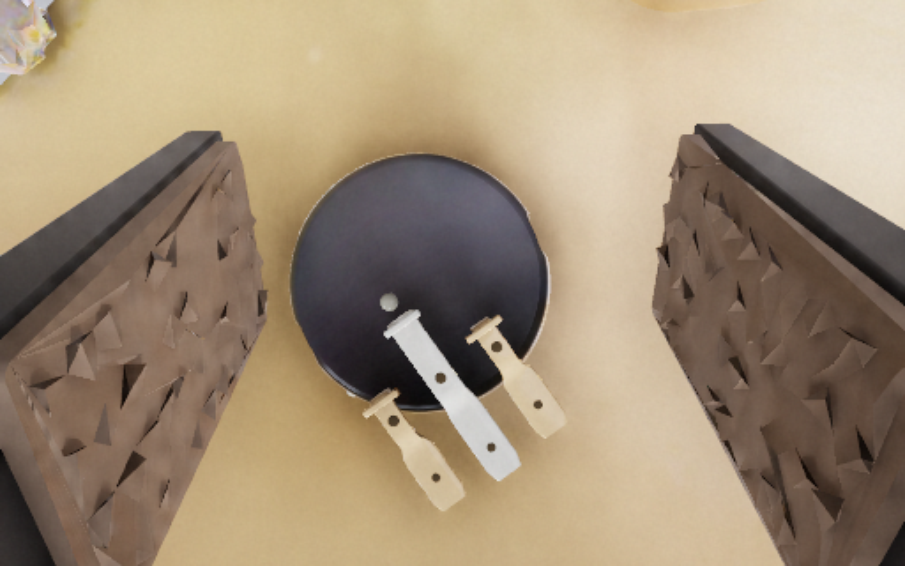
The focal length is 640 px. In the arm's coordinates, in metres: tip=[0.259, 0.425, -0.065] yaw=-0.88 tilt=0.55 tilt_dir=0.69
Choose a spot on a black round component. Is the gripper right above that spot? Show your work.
Black round component: at (373, 266)
Spot straight below the gripper: (458, 238)
Offset right in the picture ≈ -0.012 m
Offset up in the picture ≈ -0.003 m
Picture right, in the arm's axes = (cos(yaw), sin(yaw)) = (cos(-0.88), sin(-0.88)) = (0.637, -0.771)
Picture up, in the arm's axes = (-sin(yaw), cos(yaw)) = (0.771, 0.637)
Move = offset right × picture right + offset up × picture up = -0.012 × (0.637, -0.771) + (-0.003) × (0.771, 0.637) = (-0.010, 0.007) m
New position = tip + move = (0.259, 0.425) + (-0.010, 0.007) = (0.249, 0.432) m
Length of the move = √((-0.010)² + 0.007²) = 0.012 m
Lined up (within 0.02 m)? 0.012 < 0.02, so yes
